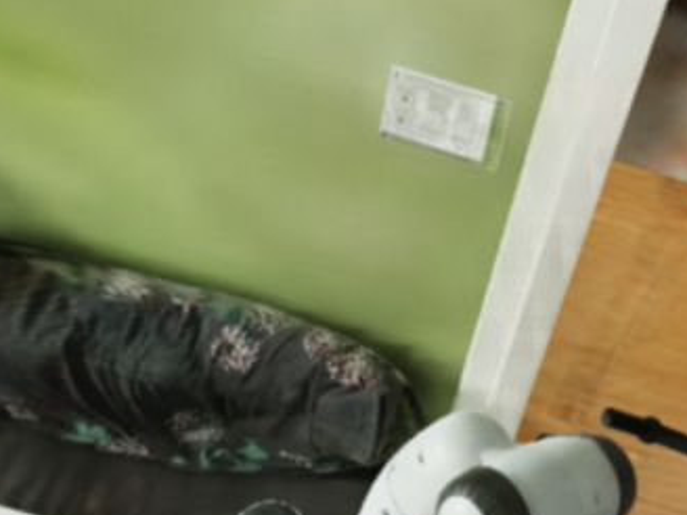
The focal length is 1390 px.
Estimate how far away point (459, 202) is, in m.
2.14
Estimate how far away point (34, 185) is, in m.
2.29
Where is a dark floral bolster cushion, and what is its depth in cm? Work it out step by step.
Location: (336, 396)
Endpoints: (132, 458), (178, 283)
Span in the image = sqrt((178 - 132)^2 + (458 - 283)^2) = 181 px
True span ≈ 30.1 cm
Distance = focal length * true span / span in the image = 1390 * 30.1 / 181 = 231.2 cm
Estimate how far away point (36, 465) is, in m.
2.27
